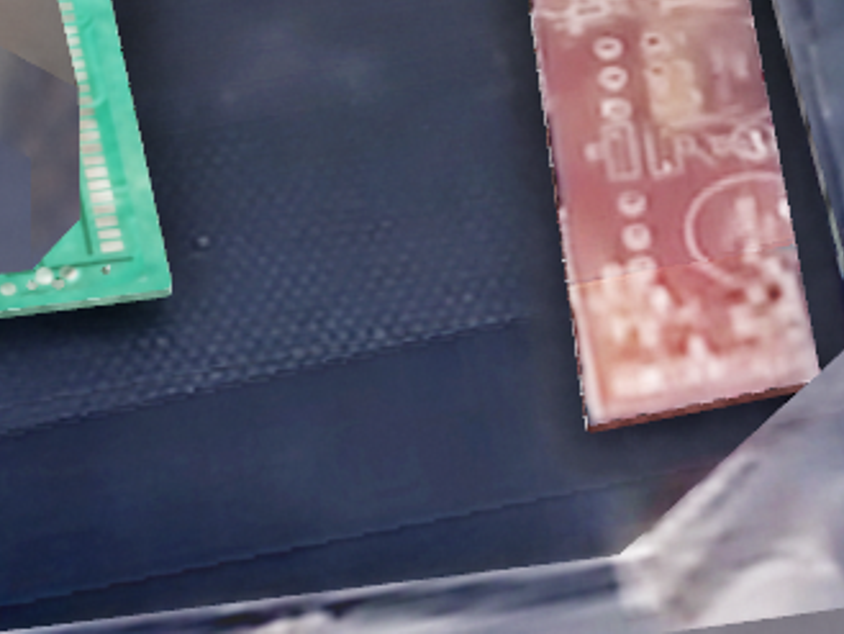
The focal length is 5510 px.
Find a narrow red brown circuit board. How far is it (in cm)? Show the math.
Pixel: (652, 245)
Edges: (541, 91), (761, 61)
Size in pixels = √((761 − 541)² + (91 − 61)²) = 222 px
Real size ≈ 2.7 cm
Distance from the camera = focal length × real size / size in pixels = 5510 × 2.7 / 222 = 67.0 cm
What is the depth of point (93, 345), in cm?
62.2
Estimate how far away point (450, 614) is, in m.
0.596
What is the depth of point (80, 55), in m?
0.645
